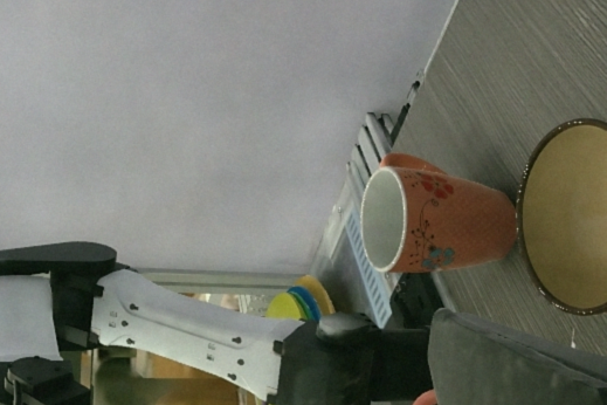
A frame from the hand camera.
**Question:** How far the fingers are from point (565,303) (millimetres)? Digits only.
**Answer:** 368

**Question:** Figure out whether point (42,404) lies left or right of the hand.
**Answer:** left

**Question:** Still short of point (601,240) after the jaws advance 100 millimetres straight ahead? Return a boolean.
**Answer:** True

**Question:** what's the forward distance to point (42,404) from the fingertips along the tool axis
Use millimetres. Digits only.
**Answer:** 174

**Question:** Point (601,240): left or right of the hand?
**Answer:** right

